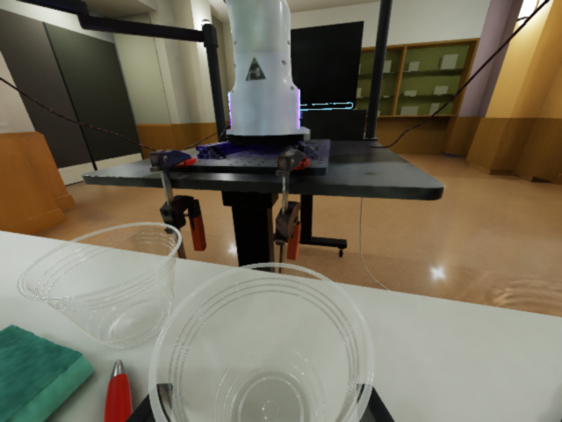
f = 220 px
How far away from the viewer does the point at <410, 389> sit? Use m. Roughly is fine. 0.14 m.
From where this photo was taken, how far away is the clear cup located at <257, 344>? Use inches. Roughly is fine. 6 in.
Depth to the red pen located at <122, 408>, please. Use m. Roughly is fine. 0.13 m.
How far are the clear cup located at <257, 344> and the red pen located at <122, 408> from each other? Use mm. 82 mm.
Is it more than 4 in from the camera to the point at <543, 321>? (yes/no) Yes.
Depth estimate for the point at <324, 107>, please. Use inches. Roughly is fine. 31 in.
